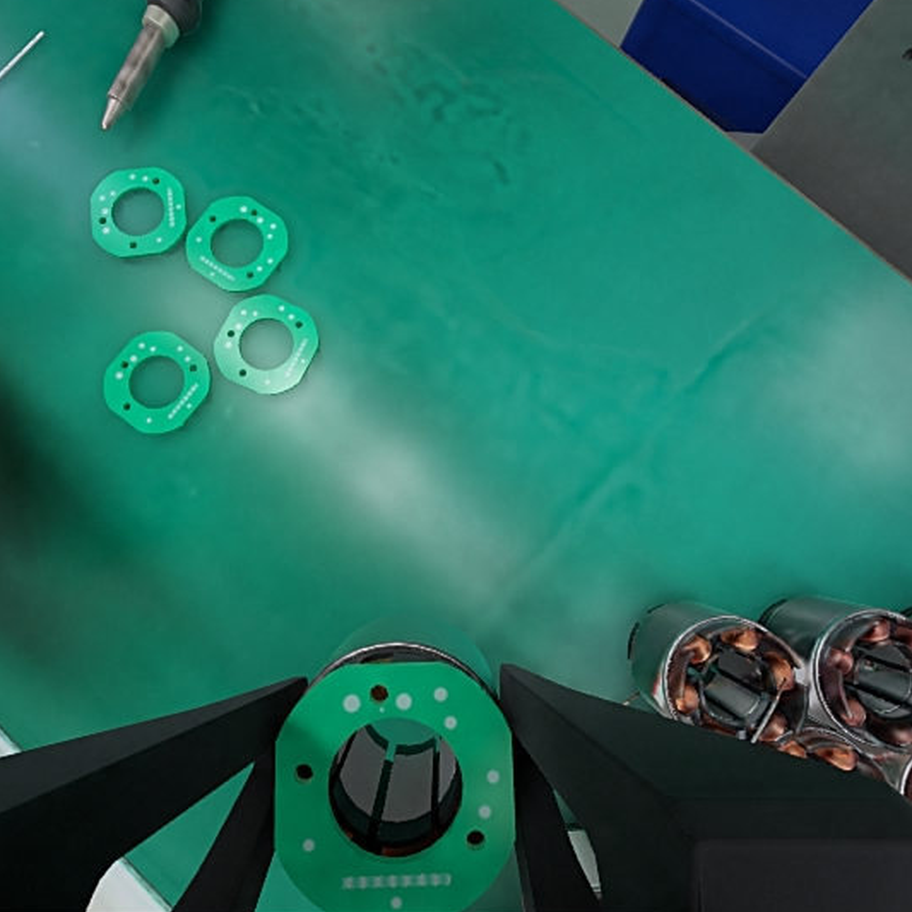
Q: Is the green ring board seen at column 112, row 384 less than 130 mm from the gripper's fingertips? Yes or no?
A: no
